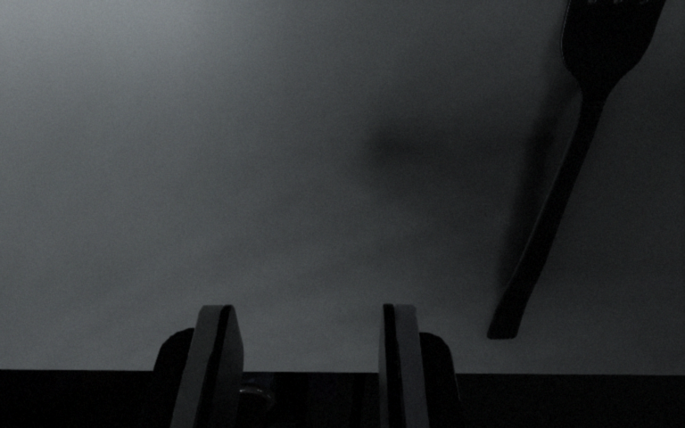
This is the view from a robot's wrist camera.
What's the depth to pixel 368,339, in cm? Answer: 23.0 cm.
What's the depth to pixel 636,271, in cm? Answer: 20.2 cm.
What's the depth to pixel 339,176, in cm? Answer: 16.7 cm.
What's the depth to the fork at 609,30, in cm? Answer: 13.4 cm.
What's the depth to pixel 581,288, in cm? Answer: 20.8 cm.
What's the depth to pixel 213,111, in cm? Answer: 15.0 cm.
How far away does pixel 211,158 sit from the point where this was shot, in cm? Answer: 16.1 cm.
